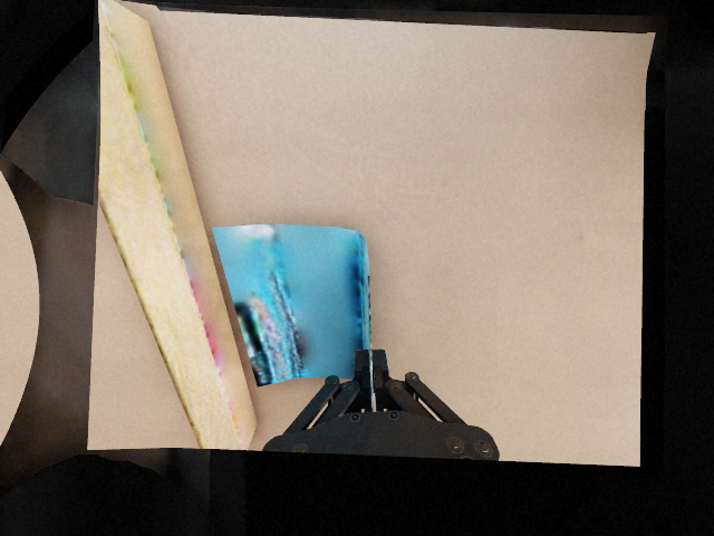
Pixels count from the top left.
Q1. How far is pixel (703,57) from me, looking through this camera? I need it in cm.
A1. Approx. 1.4 centimeters

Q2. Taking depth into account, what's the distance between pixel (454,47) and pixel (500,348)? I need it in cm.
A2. Approx. 19.0 centimeters

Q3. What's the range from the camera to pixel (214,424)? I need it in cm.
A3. Approx. 19.6 centimeters

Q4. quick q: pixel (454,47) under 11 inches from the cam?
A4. Yes

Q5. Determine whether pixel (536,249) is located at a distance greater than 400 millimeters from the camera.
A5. No

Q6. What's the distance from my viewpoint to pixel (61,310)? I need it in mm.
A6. Approx. 13 millimeters

